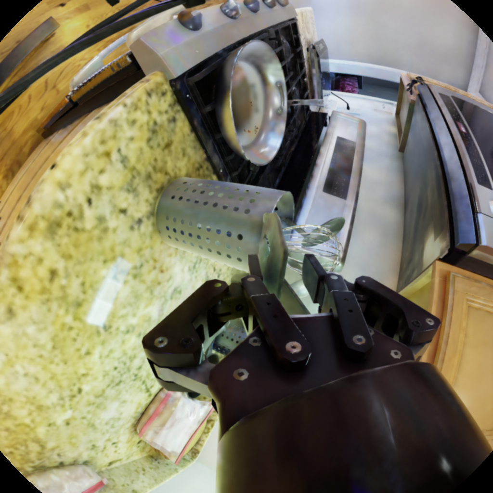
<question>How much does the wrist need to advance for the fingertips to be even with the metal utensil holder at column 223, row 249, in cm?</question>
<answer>Around 10.2 cm forward.</answer>
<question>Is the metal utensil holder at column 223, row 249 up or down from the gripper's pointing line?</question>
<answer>Shift down.</answer>
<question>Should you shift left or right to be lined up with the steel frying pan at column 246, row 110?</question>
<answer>Looks like left.</answer>
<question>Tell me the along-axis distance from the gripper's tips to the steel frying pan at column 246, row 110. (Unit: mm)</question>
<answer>Estimated 329 mm.</answer>
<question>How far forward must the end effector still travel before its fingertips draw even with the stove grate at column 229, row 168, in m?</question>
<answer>0.322 m more.</answer>
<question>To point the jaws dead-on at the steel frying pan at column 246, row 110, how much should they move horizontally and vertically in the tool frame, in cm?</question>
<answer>The gripper should go 1.9 cm left and 19.9 cm up.</answer>
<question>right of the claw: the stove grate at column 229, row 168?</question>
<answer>Nope.</answer>
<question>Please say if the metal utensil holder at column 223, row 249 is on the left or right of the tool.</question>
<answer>Left, no doubt.</answer>
